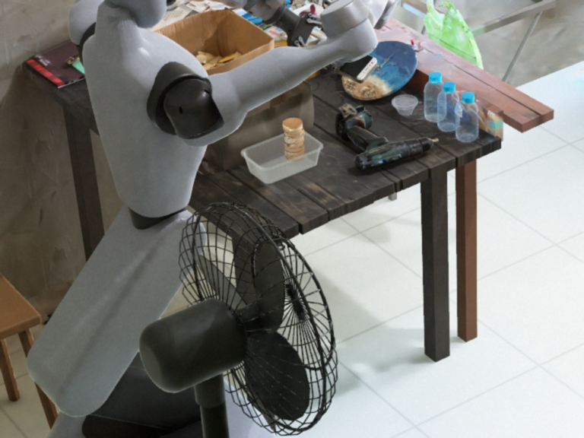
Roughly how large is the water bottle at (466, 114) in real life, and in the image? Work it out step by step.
True size: about 12.3 cm
Edge pixels: (466, 92), (466, 142)
Size in the image = 142 - 92 = 50 px
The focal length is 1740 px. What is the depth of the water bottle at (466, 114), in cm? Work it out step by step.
Depth = focal length * true size / size in the image = 1740 * 12.3 / 50 = 428.0 cm
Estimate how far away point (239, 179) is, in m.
4.134
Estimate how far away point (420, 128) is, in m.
4.287
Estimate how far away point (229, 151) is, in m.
4.142
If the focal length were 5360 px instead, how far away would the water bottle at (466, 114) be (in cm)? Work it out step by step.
Depth = focal length * true size / size in the image = 5360 * 12.3 / 50 = 1318.6 cm
